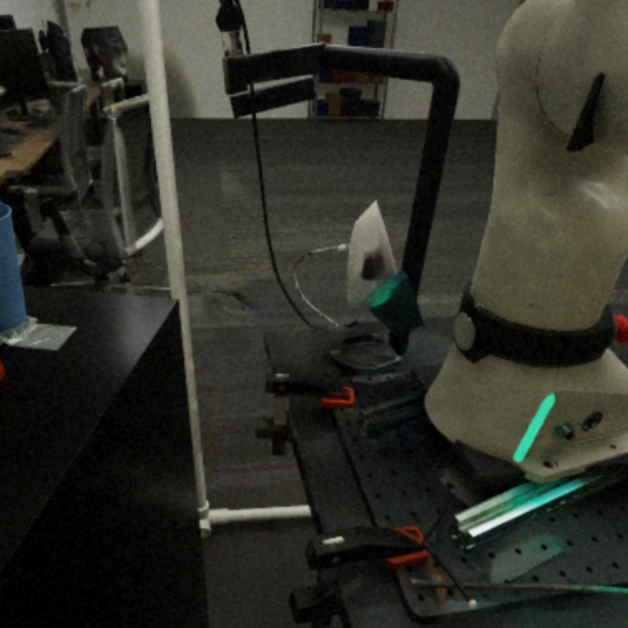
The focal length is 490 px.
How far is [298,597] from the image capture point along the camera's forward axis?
41.5 centimetres

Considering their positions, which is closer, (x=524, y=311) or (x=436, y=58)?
(x=524, y=311)

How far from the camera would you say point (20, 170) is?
203.4cm

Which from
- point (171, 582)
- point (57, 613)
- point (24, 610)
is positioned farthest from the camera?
point (171, 582)

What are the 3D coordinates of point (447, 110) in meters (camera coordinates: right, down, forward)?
(0.141, -0.216, 0.552)

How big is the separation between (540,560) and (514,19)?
454 mm

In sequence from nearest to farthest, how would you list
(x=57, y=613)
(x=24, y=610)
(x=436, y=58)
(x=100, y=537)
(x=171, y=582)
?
1. (x=24, y=610)
2. (x=57, y=613)
3. (x=100, y=537)
4. (x=436, y=58)
5. (x=171, y=582)

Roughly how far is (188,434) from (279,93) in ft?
1.726

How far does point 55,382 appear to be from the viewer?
0.465m

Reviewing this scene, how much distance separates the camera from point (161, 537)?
0.633 meters

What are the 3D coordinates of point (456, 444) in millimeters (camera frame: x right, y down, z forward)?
(140, 130, 493)

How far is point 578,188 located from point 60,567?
1.659ft

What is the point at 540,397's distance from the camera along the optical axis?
43.9 centimetres

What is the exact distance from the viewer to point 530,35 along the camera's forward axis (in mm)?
386

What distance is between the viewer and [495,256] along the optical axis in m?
0.428

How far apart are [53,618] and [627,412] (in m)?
0.545

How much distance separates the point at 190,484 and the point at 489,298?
0.550m

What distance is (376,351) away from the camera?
671mm

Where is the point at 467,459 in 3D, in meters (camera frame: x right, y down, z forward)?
(0.144, 0.139, 0.472)

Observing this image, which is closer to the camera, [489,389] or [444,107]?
[489,389]

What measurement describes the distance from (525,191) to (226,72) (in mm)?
412

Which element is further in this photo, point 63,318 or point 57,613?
point 63,318

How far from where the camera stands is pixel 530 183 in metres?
0.413
